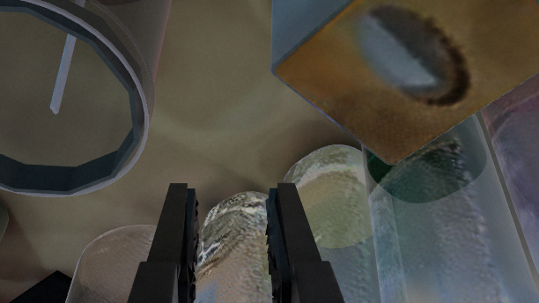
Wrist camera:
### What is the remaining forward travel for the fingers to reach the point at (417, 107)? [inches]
~7.7 inches

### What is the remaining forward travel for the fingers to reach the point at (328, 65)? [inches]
~7.5 inches

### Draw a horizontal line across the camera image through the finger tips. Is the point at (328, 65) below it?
no

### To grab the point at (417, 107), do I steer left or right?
right

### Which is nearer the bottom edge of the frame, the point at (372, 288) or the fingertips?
the point at (372, 288)

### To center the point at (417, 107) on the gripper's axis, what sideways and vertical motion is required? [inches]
4.2 inches right, then 2.0 inches down

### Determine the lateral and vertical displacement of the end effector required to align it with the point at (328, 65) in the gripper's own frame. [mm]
54 millimetres right, then 26 millimetres down

